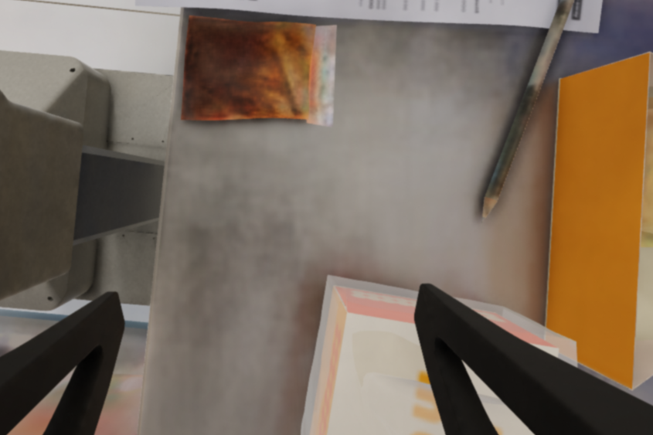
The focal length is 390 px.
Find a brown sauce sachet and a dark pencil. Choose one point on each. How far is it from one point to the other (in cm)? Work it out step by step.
Brown sauce sachet: at (236, 78), depth ≈ 24.1 cm
Dark pencil: at (494, 195), depth ≈ 24.0 cm
Gap across the image ≈ 17.6 cm
Depth gap = 24.1 - 24.0 = 0.1 cm
Distance = sqrt(gap across the image^2 + depth gap^2) = sqrt(17.6^2 + 0.1^2) = 17.6 cm
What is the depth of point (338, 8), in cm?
24.8
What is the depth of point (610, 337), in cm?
20.5
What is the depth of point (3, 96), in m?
0.297
